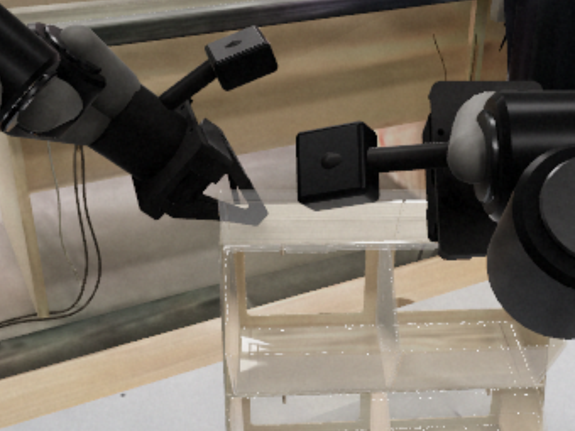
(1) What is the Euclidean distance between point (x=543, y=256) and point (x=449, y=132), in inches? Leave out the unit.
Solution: 7.7
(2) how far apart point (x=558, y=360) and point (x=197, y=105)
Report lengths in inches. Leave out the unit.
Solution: 54.6
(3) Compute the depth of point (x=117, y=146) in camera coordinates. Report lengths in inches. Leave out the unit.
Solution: 25.1
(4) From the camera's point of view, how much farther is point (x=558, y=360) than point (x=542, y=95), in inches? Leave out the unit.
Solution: 22.8
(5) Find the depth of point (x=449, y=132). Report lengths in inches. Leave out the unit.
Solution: 20.1
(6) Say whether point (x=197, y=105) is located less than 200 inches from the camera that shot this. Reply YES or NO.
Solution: YES
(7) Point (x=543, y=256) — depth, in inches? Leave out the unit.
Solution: 12.8
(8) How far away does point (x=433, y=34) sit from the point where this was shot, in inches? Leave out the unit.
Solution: 91.8
